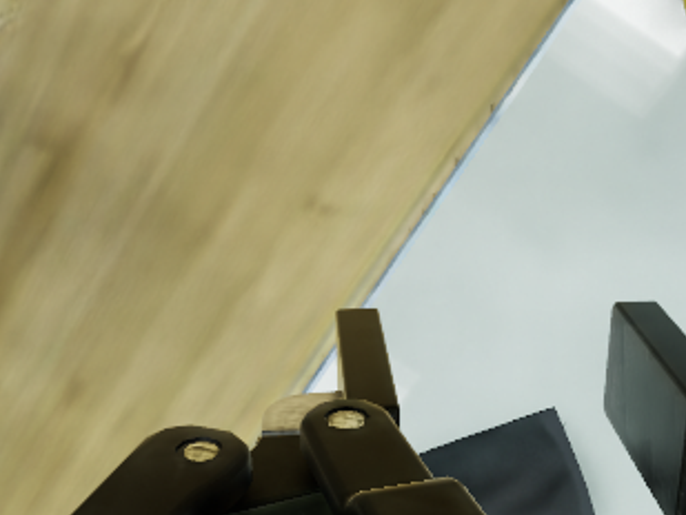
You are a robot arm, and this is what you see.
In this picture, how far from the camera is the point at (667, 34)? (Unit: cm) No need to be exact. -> 20 cm
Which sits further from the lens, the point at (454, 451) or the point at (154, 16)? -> The point at (454, 451)
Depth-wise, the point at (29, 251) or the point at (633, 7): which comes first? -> The point at (633, 7)
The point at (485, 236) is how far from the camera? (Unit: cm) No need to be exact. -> 22 cm
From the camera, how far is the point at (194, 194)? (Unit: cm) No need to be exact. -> 22 cm
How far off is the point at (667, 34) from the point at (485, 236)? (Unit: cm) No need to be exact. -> 5 cm
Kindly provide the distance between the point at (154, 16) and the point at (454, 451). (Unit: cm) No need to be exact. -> 12 cm
